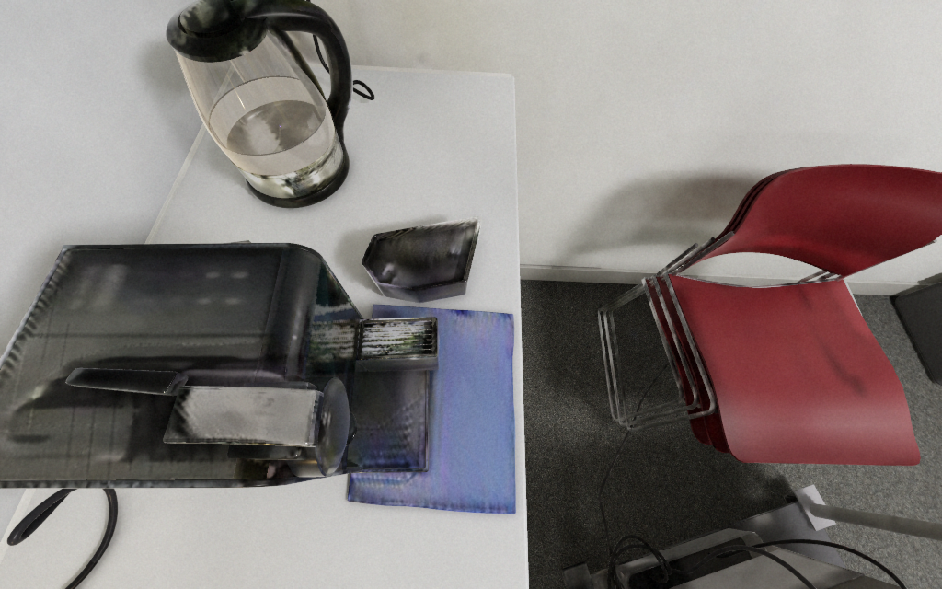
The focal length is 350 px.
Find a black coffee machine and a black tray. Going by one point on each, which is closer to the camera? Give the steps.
Black coffee machine: pixel (260, 411), depth ≈ 20.9 cm
Black tray: pixel (412, 277), depth ≈ 49.9 cm
Compare the depths: 20.9 < 49.9
Closer: black coffee machine
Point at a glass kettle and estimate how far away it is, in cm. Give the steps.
Location: (293, 118)
Opposite edges: (204, 124), (350, 62)
Apparent span = √((350 − 204)² + (124 − 62)²) = 159 px
True span ≈ 20.9 cm
Depth = focal length × true span / apparent span = 350 × 20.9 / 159 = 46.0 cm
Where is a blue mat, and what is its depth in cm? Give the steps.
Location: (486, 430)
Opposite edges: (431, 508), (444, 309)
Apparent span = √((444 − 431)² + (508 − 309)²) = 199 px
True span ≈ 24.8 cm
Depth = focal length × true span / apparent span = 350 × 24.8 / 199 = 43.6 cm
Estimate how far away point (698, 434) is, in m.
0.90
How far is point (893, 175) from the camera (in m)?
0.73
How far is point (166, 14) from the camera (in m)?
0.56
